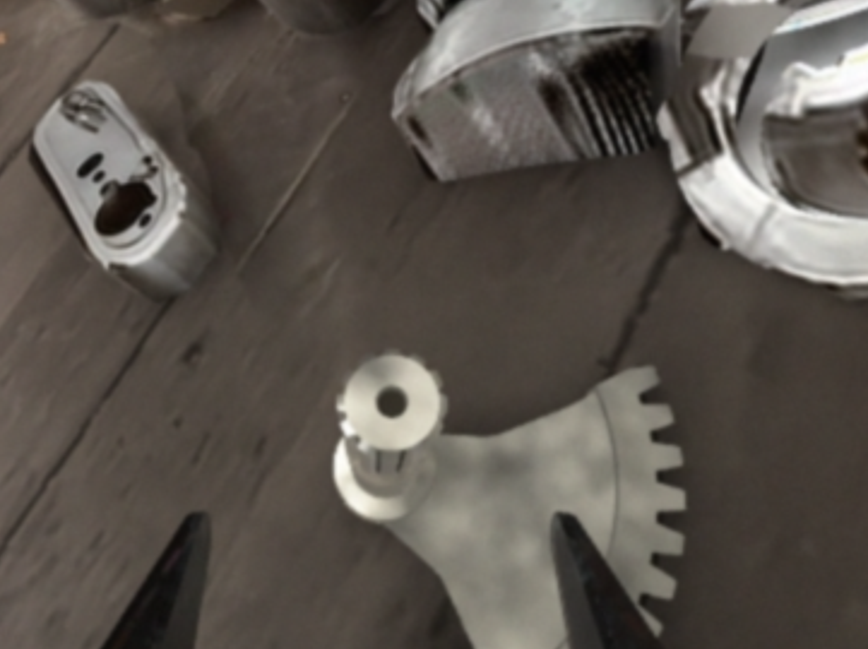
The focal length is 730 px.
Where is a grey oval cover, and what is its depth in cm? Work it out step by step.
Position in the image: (138, 176)
Endpoints: (72, 233), (172, 156)
Span in pixels = √((172 - 72)² + (233 - 156)²) = 126 px
Physical span ≈ 5.2 cm
Depth = focal length · physical span / span in pixels = 730 · 5.2 / 126 = 30.1 cm
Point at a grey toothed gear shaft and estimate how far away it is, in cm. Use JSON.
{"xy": [424, 486], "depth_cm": 19.4}
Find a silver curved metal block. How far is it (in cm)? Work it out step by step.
Position in the image: (578, 70)
Endpoints: (397, 86), (680, 45)
Span in pixels = √((680 - 397)² + (86 - 45)²) = 286 px
Physical span ≈ 9.1 cm
Depth = focal length · physical span / span in pixels = 730 · 9.1 / 286 = 23.2 cm
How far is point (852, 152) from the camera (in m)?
0.210
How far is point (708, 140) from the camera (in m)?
0.214
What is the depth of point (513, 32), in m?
0.221
